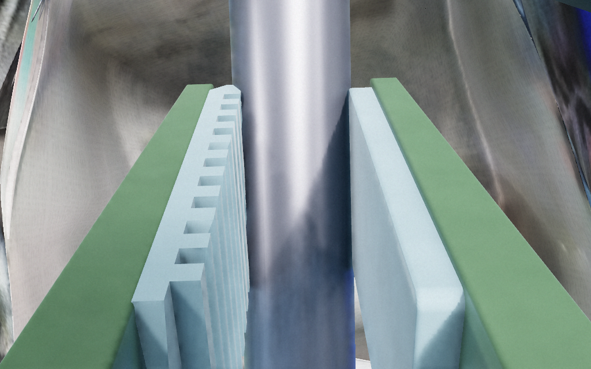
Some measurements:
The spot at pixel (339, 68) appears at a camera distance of 7.5 centimeters.
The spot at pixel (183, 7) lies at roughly 56.9 centimeters from the camera.
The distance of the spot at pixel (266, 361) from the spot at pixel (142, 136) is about 59.7 centimeters.
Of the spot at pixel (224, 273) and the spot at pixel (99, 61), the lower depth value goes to the spot at pixel (224, 273).
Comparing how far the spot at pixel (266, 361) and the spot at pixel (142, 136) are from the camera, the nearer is the spot at pixel (266, 361).
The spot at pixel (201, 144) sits 6.0 centimeters from the camera.
